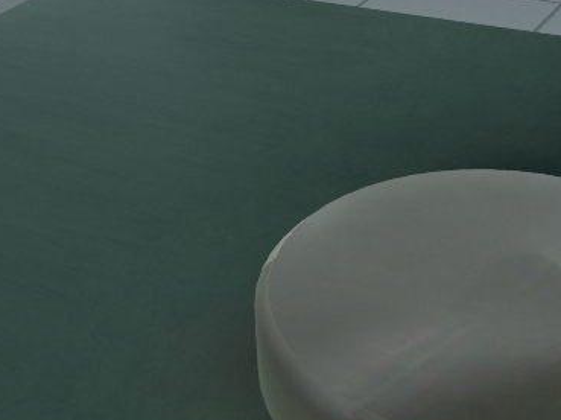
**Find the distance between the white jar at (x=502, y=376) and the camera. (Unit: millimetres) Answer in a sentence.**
The estimated depth of the white jar at (x=502, y=376) from the camera is 123mm.

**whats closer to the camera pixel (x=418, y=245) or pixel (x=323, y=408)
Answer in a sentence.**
In this photo, of pixel (x=418, y=245) and pixel (x=323, y=408), the one closer to the camera is pixel (x=323, y=408).

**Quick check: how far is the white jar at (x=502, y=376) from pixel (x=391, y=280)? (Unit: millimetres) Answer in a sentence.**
The direct distance between the white jar at (x=502, y=376) and pixel (x=391, y=280) works out to 23mm.

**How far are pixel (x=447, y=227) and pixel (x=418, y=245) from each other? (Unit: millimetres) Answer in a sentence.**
A straight line from pixel (x=447, y=227) to pixel (x=418, y=245) would be 7mm long.

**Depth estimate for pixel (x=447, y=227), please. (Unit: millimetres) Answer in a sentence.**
Pixel (x=447, y=227) is at a depth of 152mm.

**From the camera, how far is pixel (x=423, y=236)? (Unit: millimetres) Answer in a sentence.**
The distance from the camera to pixel (x=423, y=236) is 150mm.

